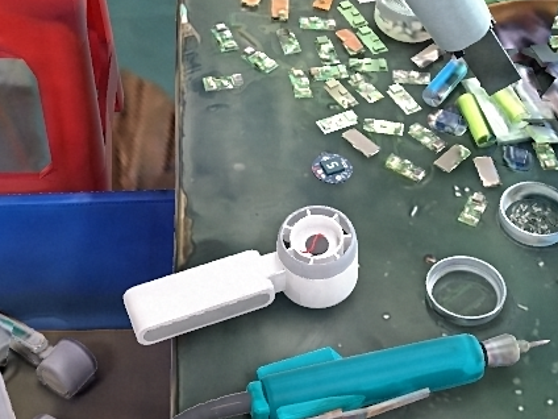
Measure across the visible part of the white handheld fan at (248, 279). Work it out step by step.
True size: about 16.7 cm
Edges: (130, 319), (357, 243)
Size in pixels = sqrt((357 - 130)^2 + (319 - 243)^2) = 239 px
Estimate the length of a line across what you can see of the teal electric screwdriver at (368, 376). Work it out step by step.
True size: about 19.3 cm
Edges: (251, 406), (517, 340)
Size in pixels = sqrt((517 - 251)^2 + (406 - 340)^2) = 274 px
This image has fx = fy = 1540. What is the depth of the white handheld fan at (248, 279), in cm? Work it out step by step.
Distance from the camera = focal length * true size / size in pixels = 1540 * 16.7 / 239 = 107.6 cm
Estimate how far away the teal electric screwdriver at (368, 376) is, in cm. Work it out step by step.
Distance from the camera = focal length * true size / size in pixels = 1540 * 19.3 / 274 = 108.5 cm
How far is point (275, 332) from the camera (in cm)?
109.6
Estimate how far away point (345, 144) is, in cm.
124.2
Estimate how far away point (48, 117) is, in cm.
194.5
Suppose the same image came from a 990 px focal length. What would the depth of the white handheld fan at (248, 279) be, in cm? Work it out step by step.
Distance from the camera = focal length * true size / size in pixels = 990 * 16.7 / 239 = 69.2 cm
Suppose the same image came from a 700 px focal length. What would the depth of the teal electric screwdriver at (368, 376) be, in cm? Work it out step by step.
Distance from the camera = focal length * true size / size in pixels = 700 * 19.3 / 274 = 49.3 cm
